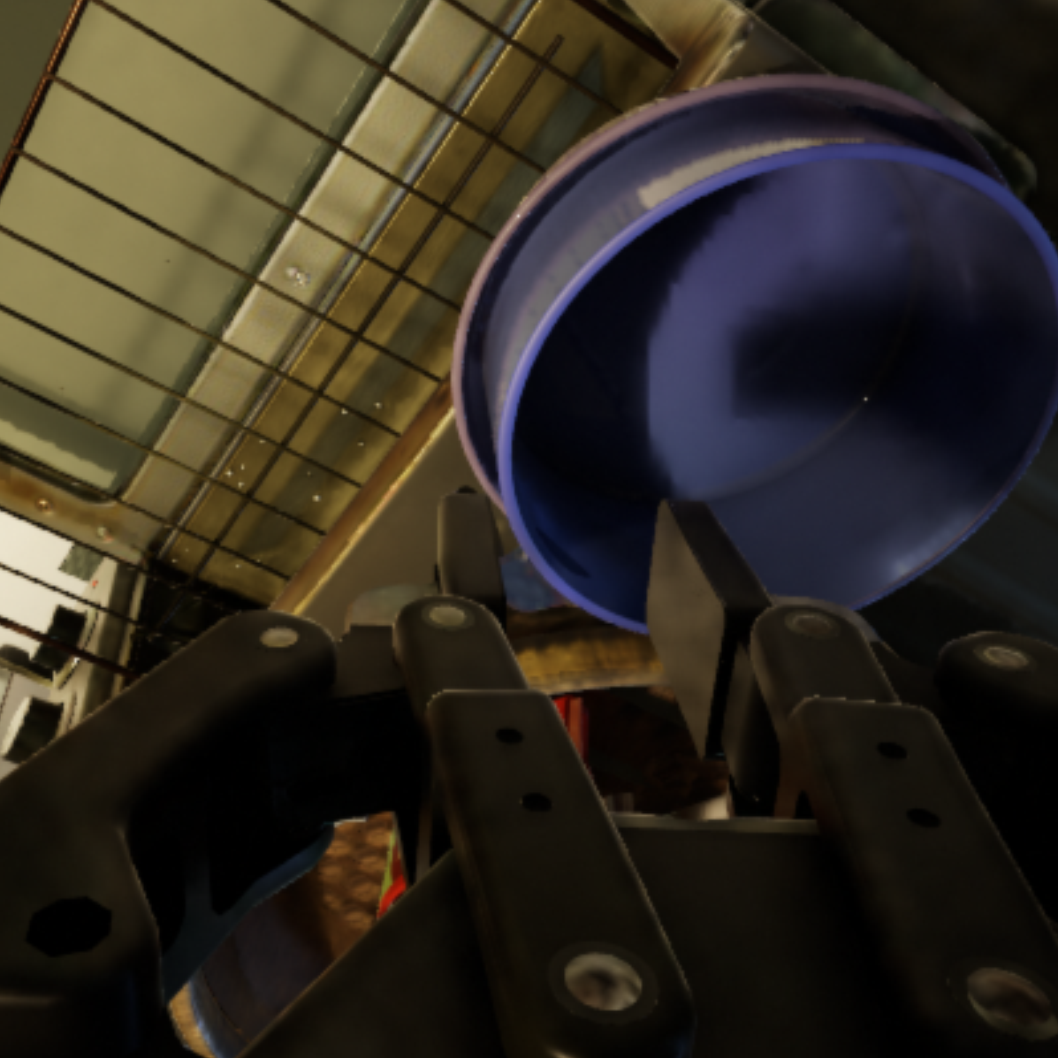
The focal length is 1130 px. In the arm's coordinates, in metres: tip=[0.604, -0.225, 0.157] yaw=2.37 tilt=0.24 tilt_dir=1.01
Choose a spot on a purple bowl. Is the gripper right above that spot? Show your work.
Purple bowl: pixel (942, 133)
Spot straight below the gripper: (498, 306)
Offset right in the image ≈ 0.076 m
Offset up in the image ≈ 0.043 m
Image right, in the arm's axes = (cos(yaw), sin(yaw)) = (cos(2.37), sin(2.37)) = (-0.717, 0.697)
Image up, in the arm's axes = (-sin(yaw), cos(yaw)) = (-0.697, -0.717)
Move = offset right × image right + offset up × image up = 0.076 × (-0.717, 0.697) + 0.043 × (-0.697, -0.717) = (-0.084, 0.022) m
Target = tip + move = (0.604, -0.225) + (-0.084, 0.022) = (0.520, -0.203) m
Length of the move = √((-0.084)² + 0.022²) = 0.087 m
Lined up (within 0.02 m)? 0.087 ≥ 0.02, so no
